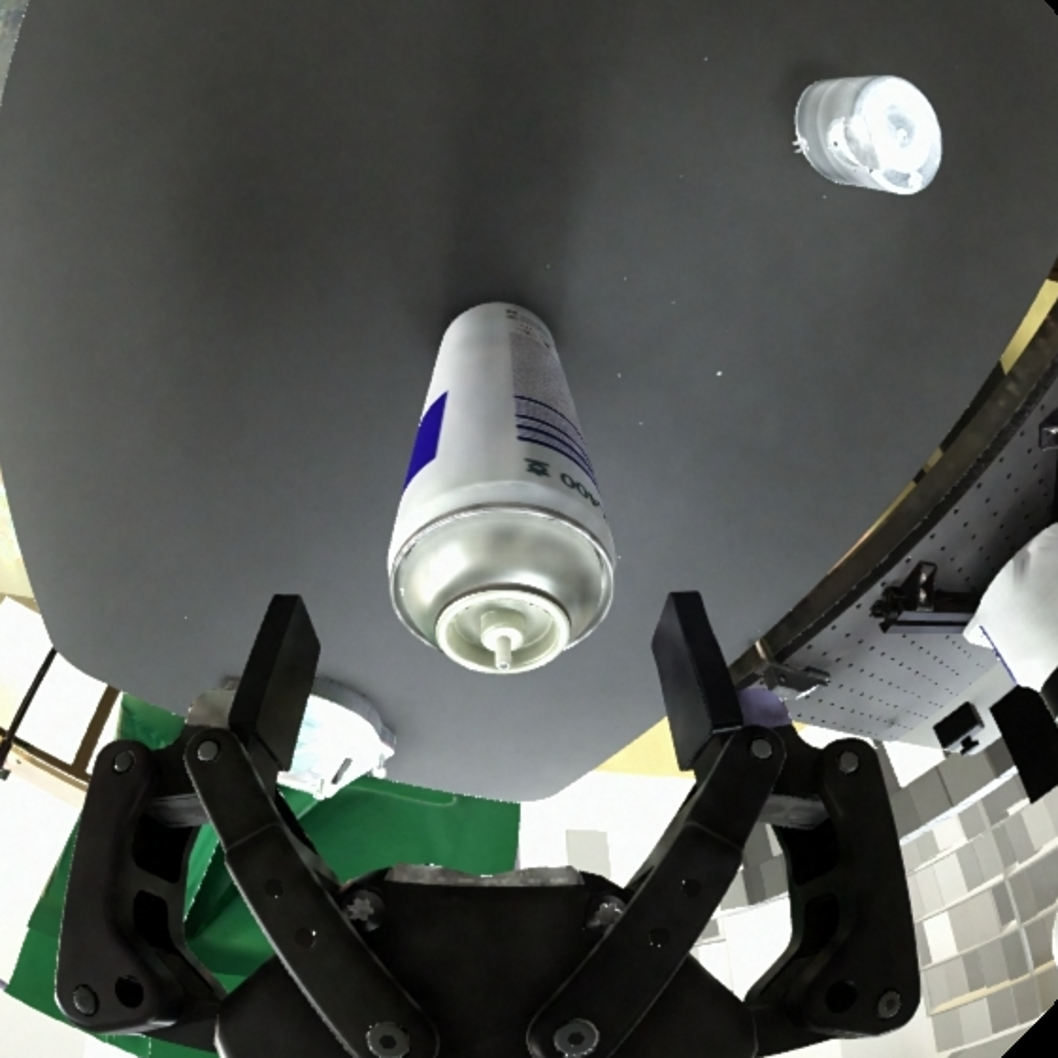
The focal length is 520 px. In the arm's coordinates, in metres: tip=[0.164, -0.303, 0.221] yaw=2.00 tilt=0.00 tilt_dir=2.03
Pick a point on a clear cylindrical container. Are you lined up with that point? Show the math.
Clear cylindrical container: pixel (894, 125)
Where the gripper would land: (489, 360)
Offset right in the image ≈ 0.177 m
Offset up in the image ≈ 0.148 m
Image right, in the arm's axes = (cos(yaw), sin(yaw)) = (cos(2.00), sin(2.00)) = (-0.416, 0.909)
Image up, in the arm's axes = (-sin(yaw), cos(yaw)) = (-0.909, -0.416)
Move = offset right * image right + offset up * image up = 0.177 * (-0.416, 0.909) + 0.148 * (-0.909, -0.416) = (-0.208, 0.099) m
New position = tip + move = (0.164, -0.303) + (-0.208, 0.099) = (-0.044, -0.204) m
Length of the move = sqrt((-0.208)^2 + 0.099^2) = 0.230 m
Lined up (within 0.02 m)? 0.230 >= 0.02, so no
